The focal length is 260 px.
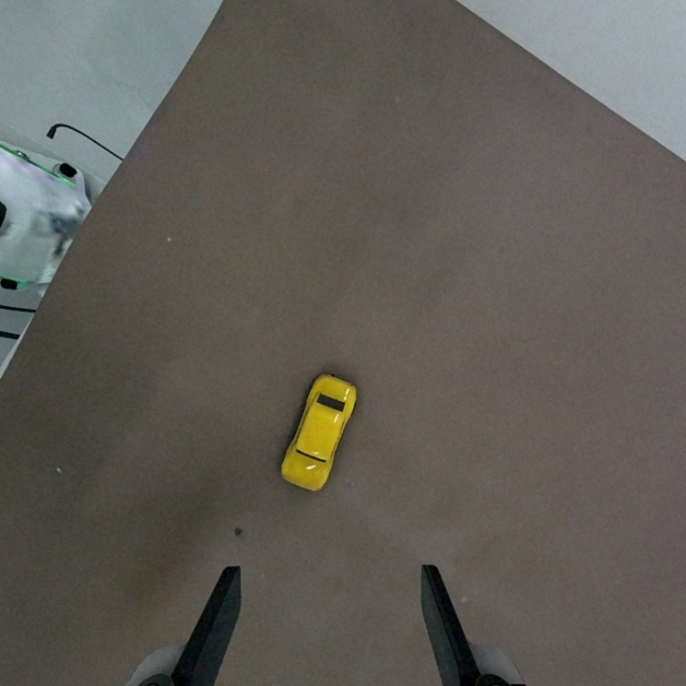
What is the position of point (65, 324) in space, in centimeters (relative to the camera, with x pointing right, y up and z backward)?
(-28.2, 1.8, -26.1)

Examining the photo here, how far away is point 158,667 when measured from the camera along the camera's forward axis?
7.8 cm

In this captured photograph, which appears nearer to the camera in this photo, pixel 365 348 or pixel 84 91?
pixel 365 348

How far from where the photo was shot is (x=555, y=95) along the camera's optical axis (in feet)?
0.824

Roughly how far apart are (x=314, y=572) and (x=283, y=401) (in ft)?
0.586

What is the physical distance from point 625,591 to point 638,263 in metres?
0.327

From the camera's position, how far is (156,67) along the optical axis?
0.763 m

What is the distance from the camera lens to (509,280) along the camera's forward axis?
10.05 inches

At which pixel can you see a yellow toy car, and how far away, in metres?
[299,464], 0.235 metres

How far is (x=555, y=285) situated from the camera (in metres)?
0.255

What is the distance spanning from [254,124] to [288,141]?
0.121 ft

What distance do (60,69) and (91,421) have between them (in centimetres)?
89.4

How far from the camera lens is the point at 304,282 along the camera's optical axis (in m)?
0.258

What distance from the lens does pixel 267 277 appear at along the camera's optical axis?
0.258 m

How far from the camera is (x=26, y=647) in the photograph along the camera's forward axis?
0.269m

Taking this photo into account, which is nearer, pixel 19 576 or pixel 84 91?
pixel 19 576

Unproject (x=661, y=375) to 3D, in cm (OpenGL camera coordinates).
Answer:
(31.0, -3.3, -25.5)
